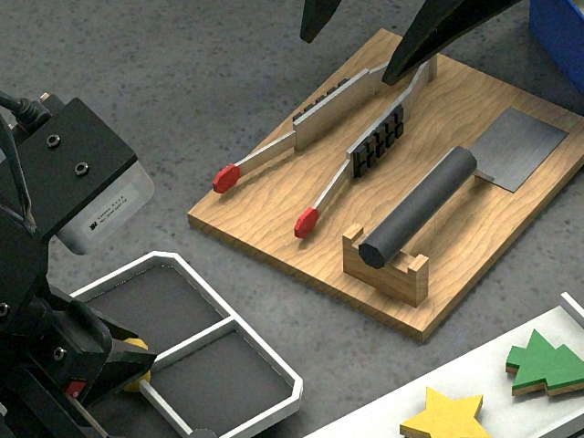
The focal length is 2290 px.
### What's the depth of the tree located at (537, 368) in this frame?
Roughly 941 mm.

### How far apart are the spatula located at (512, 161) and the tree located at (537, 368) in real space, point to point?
Roughly 166 mm.

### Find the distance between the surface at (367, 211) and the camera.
Roughly 1063 mm.

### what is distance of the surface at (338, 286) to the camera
Roughly 1030 mm.

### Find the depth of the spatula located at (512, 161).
Roughly 1081 mm.

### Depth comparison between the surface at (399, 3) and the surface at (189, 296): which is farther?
The surface at (399, 3).

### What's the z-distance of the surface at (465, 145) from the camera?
Roughly 1092 mm.

